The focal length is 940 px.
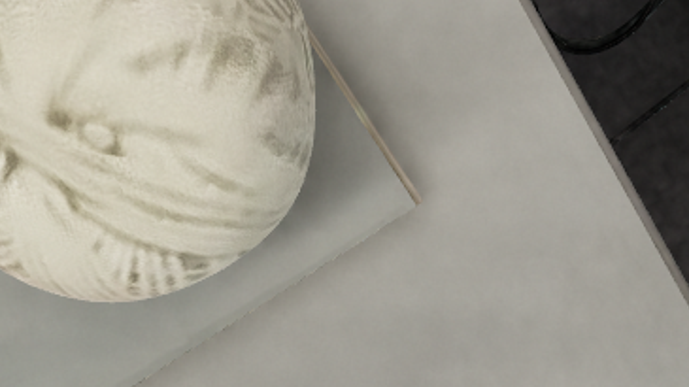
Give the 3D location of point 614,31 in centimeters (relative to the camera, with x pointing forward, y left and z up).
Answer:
(94.7, -27.2, 16.4)

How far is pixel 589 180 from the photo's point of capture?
0.785 feet

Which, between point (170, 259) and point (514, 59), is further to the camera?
point (514, 59)

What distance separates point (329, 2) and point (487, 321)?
0.092 m

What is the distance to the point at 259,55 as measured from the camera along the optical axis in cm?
16.4

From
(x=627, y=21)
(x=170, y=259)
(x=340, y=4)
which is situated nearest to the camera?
(x=170, y=259)

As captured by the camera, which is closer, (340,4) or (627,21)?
(340,4)

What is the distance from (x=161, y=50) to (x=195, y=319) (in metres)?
0.100

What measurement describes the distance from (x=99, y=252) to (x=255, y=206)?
0.029m

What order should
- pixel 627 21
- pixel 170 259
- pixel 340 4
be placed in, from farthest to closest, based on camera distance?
1. pixel 627 21
2. pixel 340 4
3. pixel 170 259

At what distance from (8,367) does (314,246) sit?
84 mm

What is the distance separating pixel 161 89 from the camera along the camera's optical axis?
0.506 feet

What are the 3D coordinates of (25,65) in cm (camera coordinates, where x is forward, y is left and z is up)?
(15.4, 5.2, 2.1)

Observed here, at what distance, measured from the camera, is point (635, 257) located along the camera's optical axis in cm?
24.4

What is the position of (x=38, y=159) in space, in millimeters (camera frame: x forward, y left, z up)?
(158, 52, 6)

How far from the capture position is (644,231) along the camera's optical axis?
0.243 m

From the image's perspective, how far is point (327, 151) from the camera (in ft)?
0.748

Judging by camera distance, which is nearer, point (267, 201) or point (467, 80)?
point (267, 201)

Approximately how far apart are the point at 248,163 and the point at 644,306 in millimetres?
132

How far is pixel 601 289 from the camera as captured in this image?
0.246 metres

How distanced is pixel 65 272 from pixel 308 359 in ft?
0.305

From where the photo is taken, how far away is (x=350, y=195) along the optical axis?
9.09 inches

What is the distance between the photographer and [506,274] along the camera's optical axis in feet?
0.801
